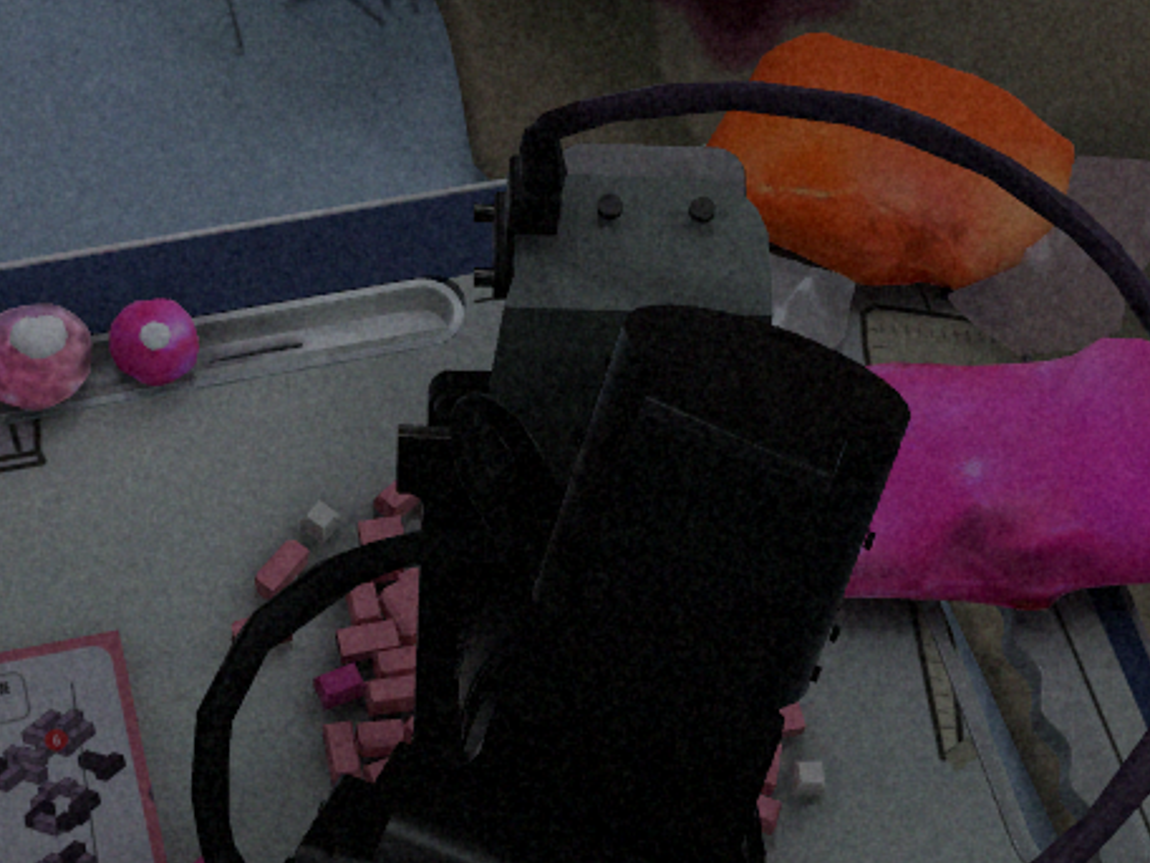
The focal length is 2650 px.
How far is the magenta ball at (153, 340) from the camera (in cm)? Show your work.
Actual size ≈ 2.6 cm
Edges: (123, 310), (186, 373)
Size in the image = √((186 − 123)² + (373 − 310)²) = 89 px
Depth = focal length × actual size / size in the image = 2650 × 2.6 / 89 = 77.4 cm
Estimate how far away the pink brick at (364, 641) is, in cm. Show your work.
Actual size ≈ 1.7 cm
Edges: (338, 647), (398, 635)
Size in the image = √((398 − 338)² + (647 − 635)²) = 61 px
Depth = focal length × actual size / size in the image = 2650 × 1.7 / 61 = 73.9 cm
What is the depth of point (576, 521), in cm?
49.6
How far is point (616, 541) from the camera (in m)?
0.465
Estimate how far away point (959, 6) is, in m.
1.086
